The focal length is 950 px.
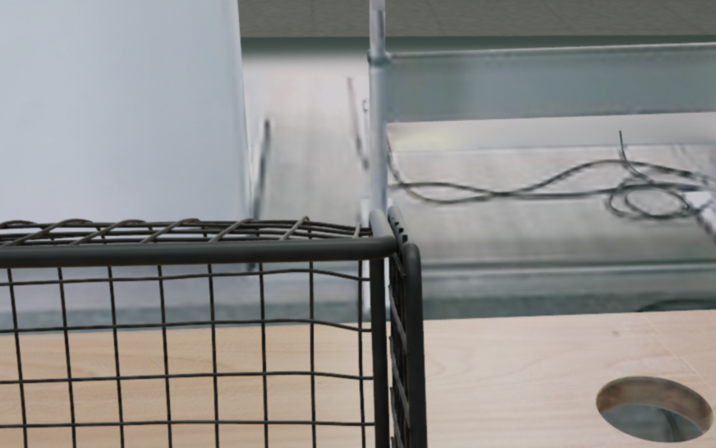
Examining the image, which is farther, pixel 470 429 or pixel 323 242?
pixel 470 429

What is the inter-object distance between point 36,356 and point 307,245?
1.149ft

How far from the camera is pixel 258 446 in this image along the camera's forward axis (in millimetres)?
397

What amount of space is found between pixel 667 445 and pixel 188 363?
8.74 inches

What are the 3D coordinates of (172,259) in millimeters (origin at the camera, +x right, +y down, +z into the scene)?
(-30, 6, 154)

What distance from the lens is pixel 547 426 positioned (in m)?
0.41

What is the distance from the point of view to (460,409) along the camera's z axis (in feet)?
1.37

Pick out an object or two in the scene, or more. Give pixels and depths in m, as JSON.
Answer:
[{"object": "black wire mesh basket", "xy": [388, 242], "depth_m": 0.156}]

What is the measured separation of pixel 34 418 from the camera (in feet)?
1.37

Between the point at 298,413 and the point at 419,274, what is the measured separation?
0.28 meters

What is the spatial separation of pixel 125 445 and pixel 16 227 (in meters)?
0.21

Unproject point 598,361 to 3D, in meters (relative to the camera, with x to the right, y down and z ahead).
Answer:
(0.115, 0.066, 0.453)

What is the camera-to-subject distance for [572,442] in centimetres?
39.6

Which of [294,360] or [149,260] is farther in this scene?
[294,360]

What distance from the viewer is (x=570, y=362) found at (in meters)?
0.45

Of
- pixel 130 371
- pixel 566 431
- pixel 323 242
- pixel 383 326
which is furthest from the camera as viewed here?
pixel 130 371

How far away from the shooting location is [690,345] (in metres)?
0.46

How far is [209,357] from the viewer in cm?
46.1
